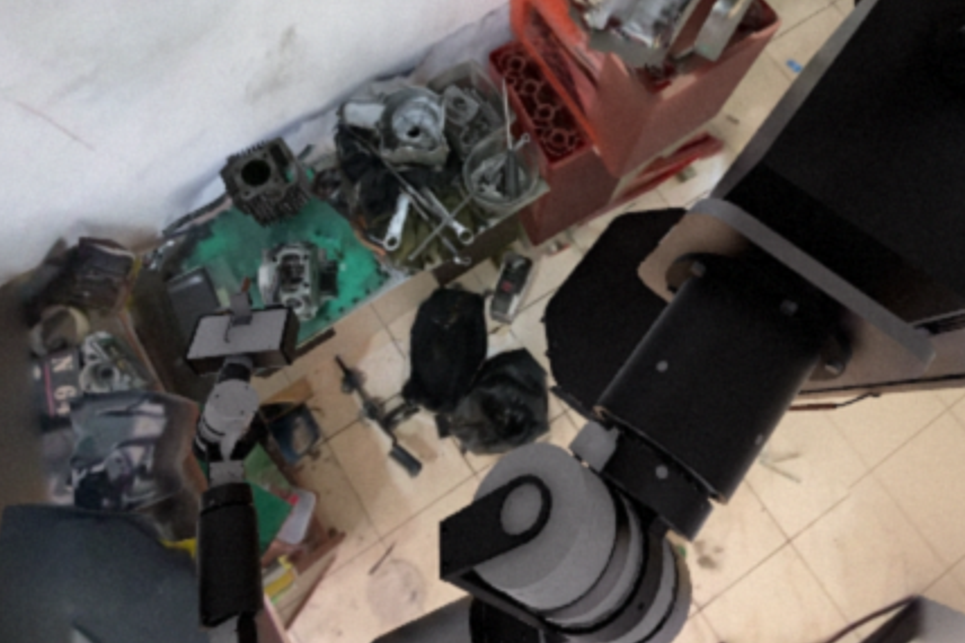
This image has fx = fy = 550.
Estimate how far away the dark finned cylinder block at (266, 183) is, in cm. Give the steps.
True size: about 14.4 cm
Edge pixels: (249, 149), (286, 223)
Size in the image = sqrt((286 - 249)^2 + (223 - 149)^2) = 83 px
Distance from the camera = focal length * true size / size in the image = 550 * 14.4 / 83 = 95.4 cm
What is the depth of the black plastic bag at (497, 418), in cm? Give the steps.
True size: about 27.9 cm
Edge pixels: (468, 448), (545, 372)
Size in the image = sqrt((545 - 468)^2 + (448 - 372)^2) = 108 px
Distance from the camera = focal length * true size / size in the image = 550 * 27.9 / 108 = 142.1 cm
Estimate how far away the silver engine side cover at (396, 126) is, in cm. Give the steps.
True size: about 17.2 cm
Edge pixels: (347, 126), (443, 126)
Size in the image = 443 - 347 = 96 px
Distance from the camera = focal length * true size / size in the image = 550 * 17.2 / 96 = 98.5 cm
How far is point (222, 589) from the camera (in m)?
0.563
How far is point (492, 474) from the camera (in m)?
0.404
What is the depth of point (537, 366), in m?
1.474
